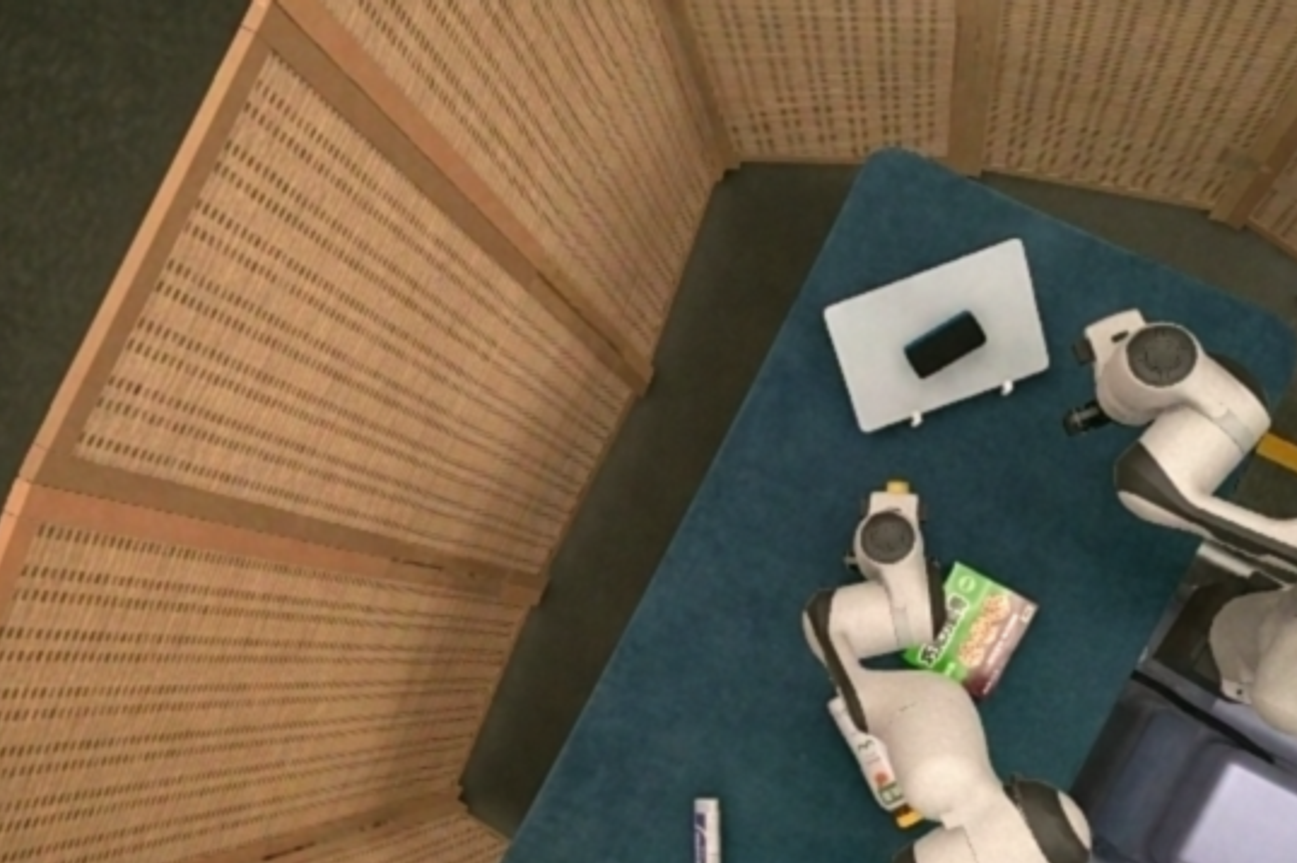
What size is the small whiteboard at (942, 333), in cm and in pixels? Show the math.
True span ≈ 29.7 cm
Endpoints: (839, 370), (1036, 301)
Span in the image = √((1036 - 839)² + (370 - 301)²) = 209 px
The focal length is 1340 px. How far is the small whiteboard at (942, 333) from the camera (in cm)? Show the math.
Depth = focal length × true span / span in the image = 1340 × 29.7 / 209 = 190.4 cm
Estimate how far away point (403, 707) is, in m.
2.399
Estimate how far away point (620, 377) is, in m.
2.696
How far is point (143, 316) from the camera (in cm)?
127.6
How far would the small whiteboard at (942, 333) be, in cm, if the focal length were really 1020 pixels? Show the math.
Depth = focal length × true span / span in the image = 1020 × 29.7 / 209 = 144.9 cm
